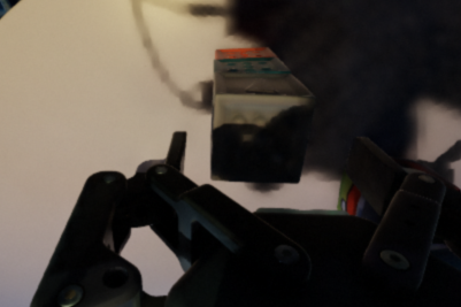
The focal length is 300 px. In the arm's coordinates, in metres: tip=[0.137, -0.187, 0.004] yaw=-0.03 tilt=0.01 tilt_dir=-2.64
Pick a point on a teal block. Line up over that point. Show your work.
Teal block: at (220, 67)
Going straight down, the gripper lands at: (251, 107)
Error right in the picture ≈ -0.023 m
Error up in the picture ≈ 0.022 m
Picture right, in the arm's axes = (cos(yaw), sin(yaw)) = (cos(-0.03), sin(-0.03)) = (1.000, -0.030)
Picture up, in the arm's axes = (-sin(yaw), cos(yaw)) = (0.030, 1.000)
Move = error right × picture right + error up × picture up = -0.023 × (1.000, -0.030) + 0.022 × (0.030, 1.000) = (-0.022, 0.023) m
Goal = tip + move = (0.137, -0.187) + (-0.022, 0.023) = (0.115, -0.164) m
Distance to move = √((-0.022)² + 0.023²) = 0.032 m
Lined up already (within 0.02 m)? 0.032 ≥ 0.02, so no
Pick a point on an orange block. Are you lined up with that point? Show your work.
Orange block: at (262, 53)
Going straight down, the gripper lands at: (251, 107)
Error right in the picture ≈ 0.019 m
Error up in the picture ≈ 0.024 m
Picture right, in the arm's axes = (cos(yaw), sin(yaw)) = (cos(-0.03), sin(-0.03)) = (1.000, -0.030)
Picture up, in the arm's axes = (-sin(yaw), cos(yaw)) = (0.030, 1.000)
Move = error right × picture right + error up × picture up = 0.019 × (1.000, -0.030) + 0.024 × (0.030, 1.000) = (0.020, 0.023) m
Goal = tip + move = (0.137, -0.187) + (0.020, 0.023) = (0.157, -0.164) m
Distance to move = √(0.020² + 0.023²) = 0.030 m
Lined up (within 0.02 m)? 0.030 ≥ 0.02, so no
